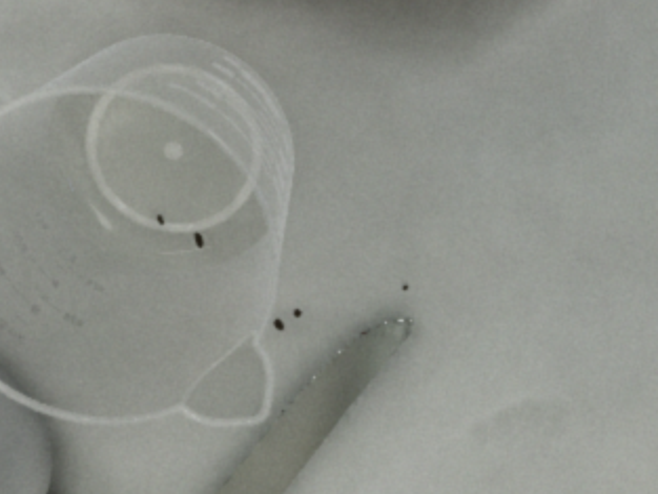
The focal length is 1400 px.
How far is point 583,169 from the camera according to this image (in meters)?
0.393

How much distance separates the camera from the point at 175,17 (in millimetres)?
388

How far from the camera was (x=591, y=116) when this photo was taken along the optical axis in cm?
38.7

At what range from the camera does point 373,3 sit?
38.1 cm

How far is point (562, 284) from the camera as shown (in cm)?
40.7

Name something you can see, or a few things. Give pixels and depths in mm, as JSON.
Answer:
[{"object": "clear measuring cup", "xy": [85, 234], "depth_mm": 406}, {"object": "red handled knife", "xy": [244, 488], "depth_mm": 434}]

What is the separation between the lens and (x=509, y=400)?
1.383 feet

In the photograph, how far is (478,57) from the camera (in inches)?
15.13

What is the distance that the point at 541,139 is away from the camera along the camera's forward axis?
39.1 centimetres
